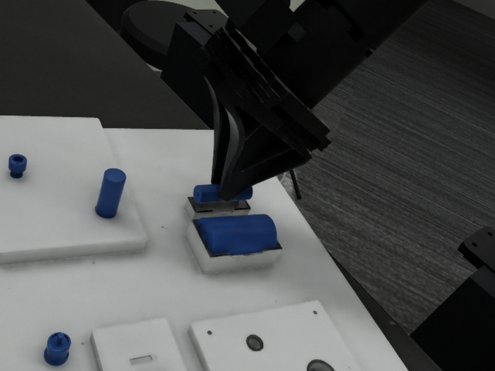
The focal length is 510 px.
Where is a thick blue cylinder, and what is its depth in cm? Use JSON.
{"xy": [217, 231], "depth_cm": 38.3}
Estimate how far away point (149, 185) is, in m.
0.45
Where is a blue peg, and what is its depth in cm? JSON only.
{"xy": [115, 185], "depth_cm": 36.4}
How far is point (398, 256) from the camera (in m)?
1.73
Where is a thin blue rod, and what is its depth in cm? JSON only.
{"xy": [213, 191], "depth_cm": 41.8}
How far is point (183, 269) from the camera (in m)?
0.39
